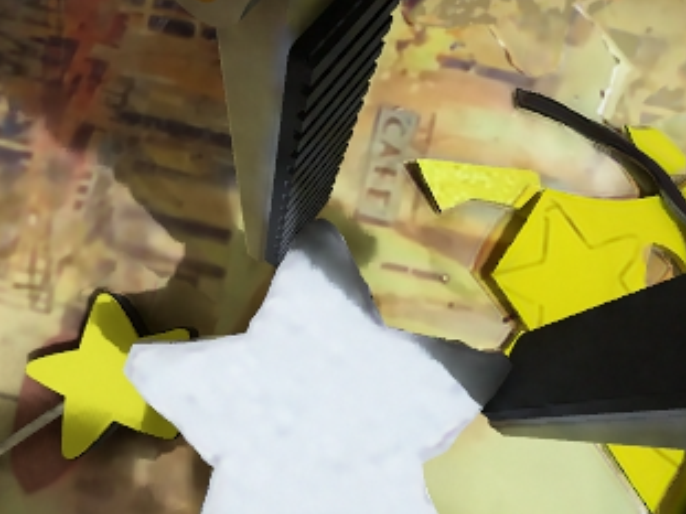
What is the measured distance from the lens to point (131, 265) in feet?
0.55

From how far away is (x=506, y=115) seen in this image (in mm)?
182

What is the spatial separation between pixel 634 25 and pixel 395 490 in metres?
0.18

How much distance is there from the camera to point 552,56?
187 mm

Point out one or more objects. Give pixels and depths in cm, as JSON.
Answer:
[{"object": "yellow foam star", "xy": [106, 411], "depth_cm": 14.6}, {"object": "long black strip", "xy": [541, 106], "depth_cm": 18.1}, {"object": "small yellow foam scrap", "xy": [504, 190], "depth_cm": 17.4}, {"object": "white star", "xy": [325, 470], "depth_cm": 9.7}]

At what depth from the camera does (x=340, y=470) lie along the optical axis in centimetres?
9.7

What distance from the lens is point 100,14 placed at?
17.9 cm

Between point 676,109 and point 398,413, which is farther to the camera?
point 676,109

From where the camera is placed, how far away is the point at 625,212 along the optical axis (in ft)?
0.57

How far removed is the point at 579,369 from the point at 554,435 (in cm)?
1.5

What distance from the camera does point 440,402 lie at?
101mm

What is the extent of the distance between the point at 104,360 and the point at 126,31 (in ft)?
0.39

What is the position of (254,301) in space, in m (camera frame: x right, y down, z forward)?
(-0.031, 0.015, 0.167)

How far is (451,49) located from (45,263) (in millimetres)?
162

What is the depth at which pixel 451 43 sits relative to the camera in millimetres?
185

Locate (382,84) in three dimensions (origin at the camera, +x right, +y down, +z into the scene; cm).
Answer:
(1.3, -6.1, 18.2)

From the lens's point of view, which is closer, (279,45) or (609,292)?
(279,45)

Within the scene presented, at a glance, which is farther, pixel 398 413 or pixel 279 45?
pixel 398 413
